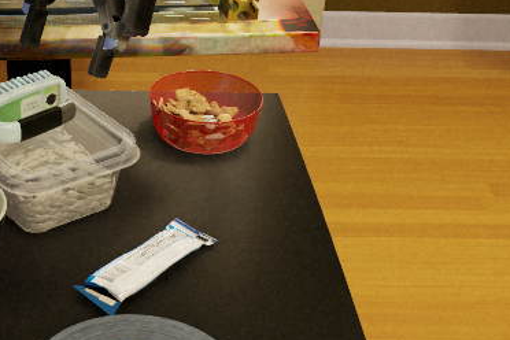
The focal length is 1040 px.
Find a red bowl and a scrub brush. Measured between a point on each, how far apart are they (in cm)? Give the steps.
Red bowl: pixel (235, 96), depth: about 113.2 cm
Scrub brush: pixel (13, 115), depth: about 96.3 cm
Offset in the image plane: about 23.0 cm
Depth offset = 113.2 - 96.3 = 16.9 cm
Total distance = sqrt(offset in the image plane^2 + depth offset^2) = sqrt(23.0^2 + 16.9^2) = 28.5 cm
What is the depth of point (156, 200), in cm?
100.3
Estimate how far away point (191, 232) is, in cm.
95.2
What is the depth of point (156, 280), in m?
0.900
